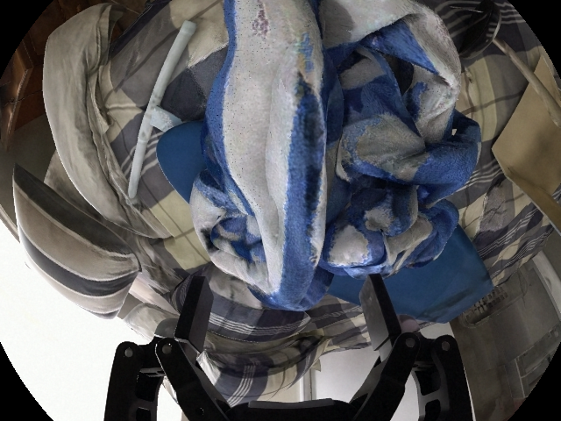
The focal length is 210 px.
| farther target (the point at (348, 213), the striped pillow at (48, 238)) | The striped pillow at (48, 238). |
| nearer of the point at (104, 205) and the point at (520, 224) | The point at (104, 205). |
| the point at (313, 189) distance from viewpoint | 155 millimeters. |
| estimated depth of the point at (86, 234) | 312 millimeters. |
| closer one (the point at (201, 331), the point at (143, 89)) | The point at (201, 331). |
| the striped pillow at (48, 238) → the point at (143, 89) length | 389 millimeters. |
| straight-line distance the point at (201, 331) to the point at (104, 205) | 412 millimeters. |
